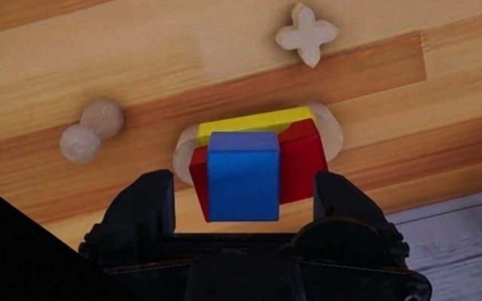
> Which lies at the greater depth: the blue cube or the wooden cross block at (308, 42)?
The wooden cross block
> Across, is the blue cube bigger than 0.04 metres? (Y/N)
N
